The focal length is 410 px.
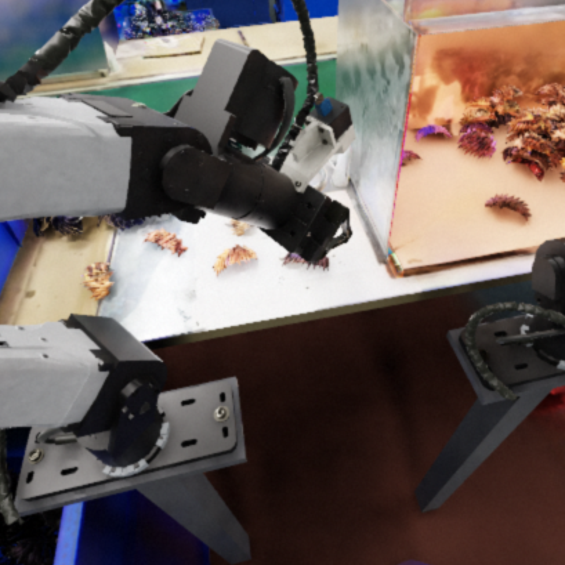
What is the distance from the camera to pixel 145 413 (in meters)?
0.351

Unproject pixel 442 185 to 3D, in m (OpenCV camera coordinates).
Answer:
(0.260, -0.159, 0.637)

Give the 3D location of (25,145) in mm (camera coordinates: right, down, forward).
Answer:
(-118, -64, 187)

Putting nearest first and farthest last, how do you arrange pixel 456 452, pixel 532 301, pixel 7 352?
1. pixel 7 352
2. pixel 456 452
3. pixel 532 301

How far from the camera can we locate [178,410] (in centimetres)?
43.8

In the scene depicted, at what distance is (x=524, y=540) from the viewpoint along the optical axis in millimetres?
1001

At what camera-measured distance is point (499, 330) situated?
0.464 meters

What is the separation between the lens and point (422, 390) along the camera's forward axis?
48.44 inches

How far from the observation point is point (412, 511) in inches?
41.52

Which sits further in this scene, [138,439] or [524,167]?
[524,167]

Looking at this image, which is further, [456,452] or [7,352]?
[456,452]

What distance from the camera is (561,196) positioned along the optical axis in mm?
603

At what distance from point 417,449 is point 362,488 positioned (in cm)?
18.0

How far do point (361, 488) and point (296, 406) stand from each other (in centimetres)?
26.4

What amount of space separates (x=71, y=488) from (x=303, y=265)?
1.141ft

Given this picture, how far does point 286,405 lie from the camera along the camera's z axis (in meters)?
1.236

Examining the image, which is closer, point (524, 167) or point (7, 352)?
point (7, 352)

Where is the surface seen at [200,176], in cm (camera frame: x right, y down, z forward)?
(-5.2, -7.1, 26.2)

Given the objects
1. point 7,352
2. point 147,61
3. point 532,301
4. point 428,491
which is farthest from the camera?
point 532,301

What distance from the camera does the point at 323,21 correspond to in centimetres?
115.3

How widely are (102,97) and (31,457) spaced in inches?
13.54

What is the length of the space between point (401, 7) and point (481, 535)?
1125 mm

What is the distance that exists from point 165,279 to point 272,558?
78.8 cm
